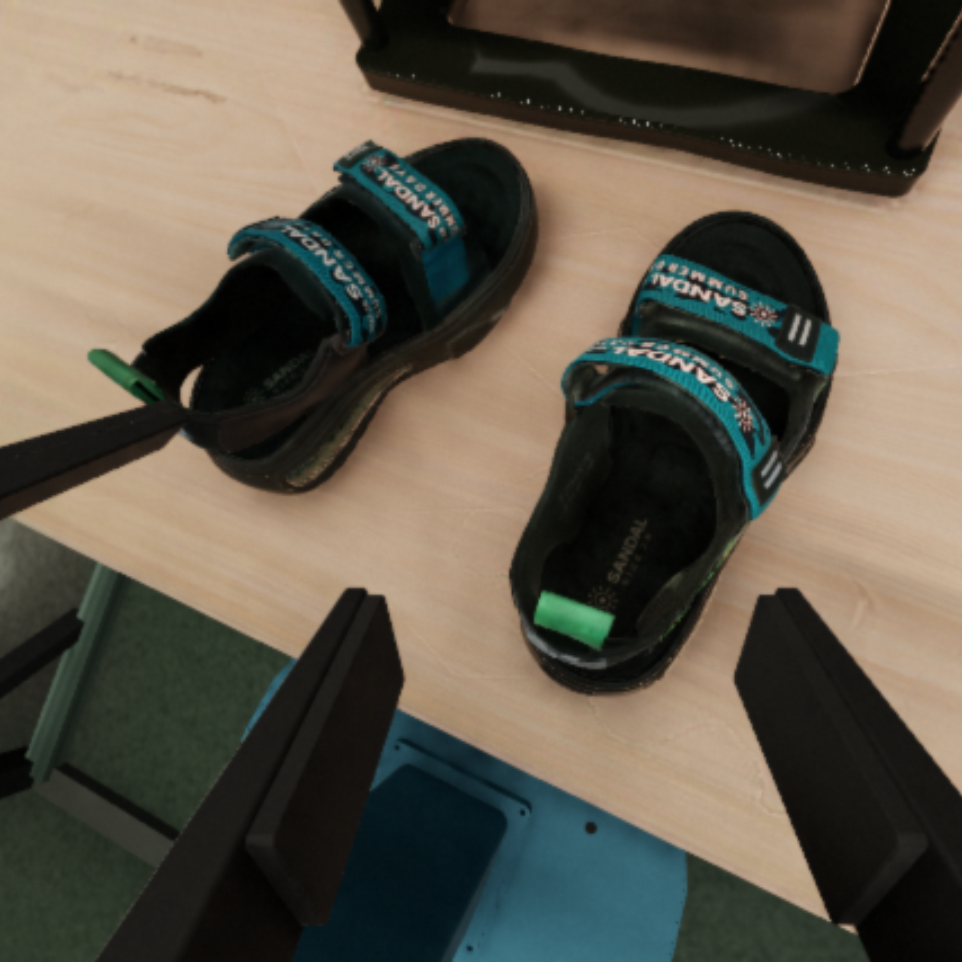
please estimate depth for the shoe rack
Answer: 19.1 cm.
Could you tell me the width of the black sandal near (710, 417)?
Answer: 6.7 cm.
